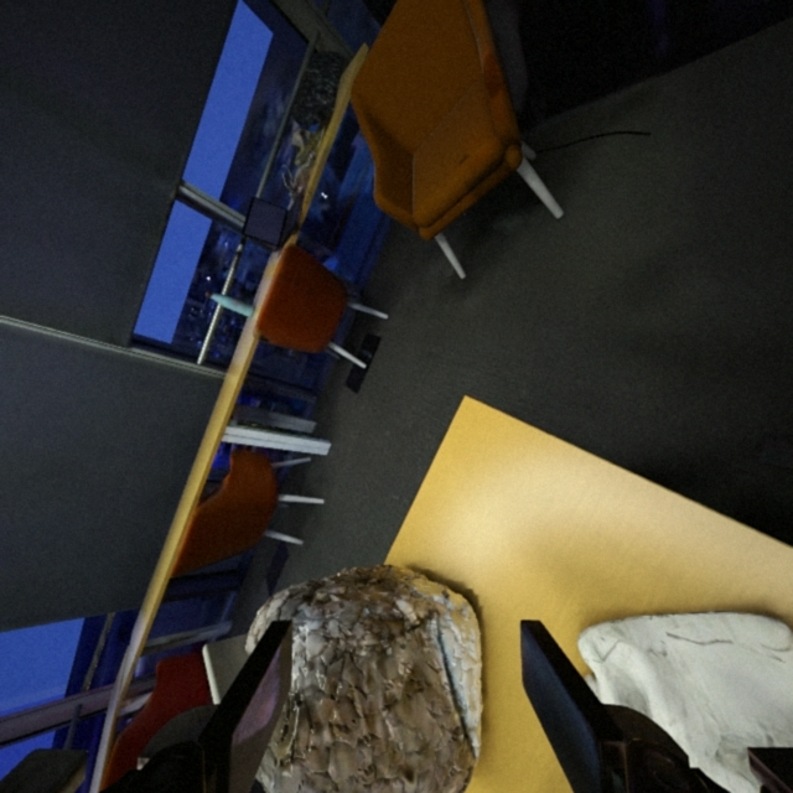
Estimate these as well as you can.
Give me the range from the camera to pixel column 745, row 700.
Options: 6 inches | 12 inches
-> 6 inches
How far forward along the gripper's pointing direction does pixel column 274, row 742 sit relative to the gripper's fingertips? No need to be exact.
-> 3 inches
How far do the fingertips need to slide left or right to match up with pixel column 745, row 700?
Options: 8 inches left | 8 inches right
-> 8 inches right
how far r the fingers from pixel column 456, row 705
Options: 6 inches | 8 inches | 17 inches | 12 inches
-> 8 inches
Operator check: pixel column 274, row 742 left or right of TCP?
Options: right | left
-> left
Tell me whether pixel column 745, row 700 is above or below the gripper axis in the wrist view, and how far.
Options: 3 inches down | 3 inches up
-> 3 inches down
